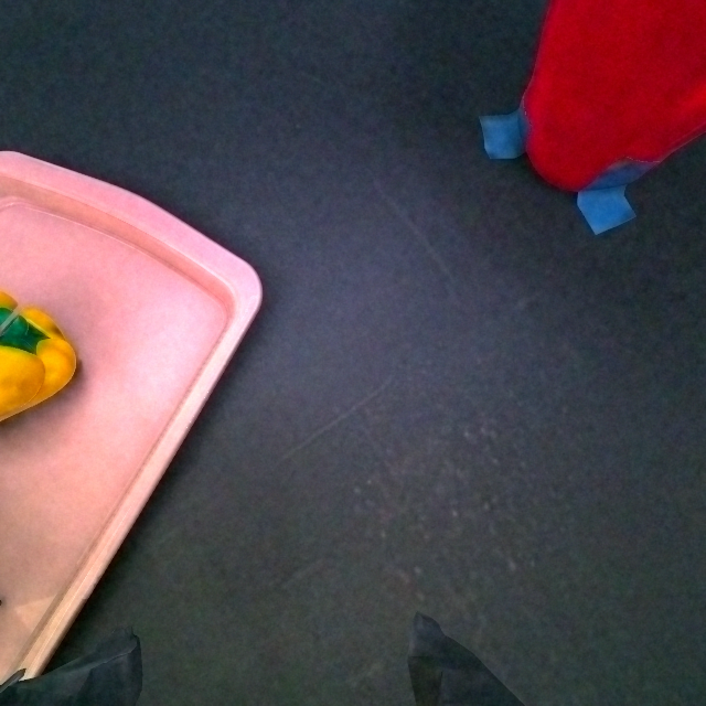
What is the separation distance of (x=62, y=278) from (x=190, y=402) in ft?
0.29

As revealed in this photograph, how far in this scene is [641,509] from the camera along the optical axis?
0.15 meters

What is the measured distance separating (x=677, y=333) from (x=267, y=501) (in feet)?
0.62

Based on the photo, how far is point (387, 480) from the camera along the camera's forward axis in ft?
0.51

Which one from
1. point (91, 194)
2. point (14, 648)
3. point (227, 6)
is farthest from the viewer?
point (227, 6)

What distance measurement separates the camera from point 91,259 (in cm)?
17.5

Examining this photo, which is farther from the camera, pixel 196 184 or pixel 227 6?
pixel 227 6

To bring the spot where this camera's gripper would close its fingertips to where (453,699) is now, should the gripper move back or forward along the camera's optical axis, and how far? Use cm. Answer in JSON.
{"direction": "back", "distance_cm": 2.2}

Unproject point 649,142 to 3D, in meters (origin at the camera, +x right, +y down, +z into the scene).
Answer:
(0.111, -0.079, 0.148)

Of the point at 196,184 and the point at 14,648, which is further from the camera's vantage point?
the point at 196,184

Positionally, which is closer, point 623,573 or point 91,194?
point 623,573

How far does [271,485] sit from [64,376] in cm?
8.7

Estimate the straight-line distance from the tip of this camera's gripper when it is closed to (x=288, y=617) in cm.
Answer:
7.8

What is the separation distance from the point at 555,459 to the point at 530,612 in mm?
57

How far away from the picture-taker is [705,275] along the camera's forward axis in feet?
0.59

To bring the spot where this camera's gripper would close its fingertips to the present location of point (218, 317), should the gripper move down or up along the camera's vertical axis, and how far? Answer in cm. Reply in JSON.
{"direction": "up", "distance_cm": 7.0}

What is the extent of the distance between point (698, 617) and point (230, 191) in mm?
258

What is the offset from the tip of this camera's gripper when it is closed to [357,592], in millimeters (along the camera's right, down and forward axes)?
(17, 33, 68)

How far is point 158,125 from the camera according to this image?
197 mm

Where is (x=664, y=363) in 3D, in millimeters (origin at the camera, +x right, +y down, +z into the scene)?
(134, 4, 169)

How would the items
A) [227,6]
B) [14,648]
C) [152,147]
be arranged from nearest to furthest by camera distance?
[14,648], [152,147], [227,6]

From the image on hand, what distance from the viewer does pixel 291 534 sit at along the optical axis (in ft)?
0.49

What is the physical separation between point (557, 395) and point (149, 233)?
0.18 meters

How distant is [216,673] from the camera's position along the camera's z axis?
0.14 metres

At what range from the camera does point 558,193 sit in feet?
0.62

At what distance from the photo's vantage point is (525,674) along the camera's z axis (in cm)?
13.8

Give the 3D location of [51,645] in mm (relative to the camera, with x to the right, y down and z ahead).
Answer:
(-97, 95, 127)
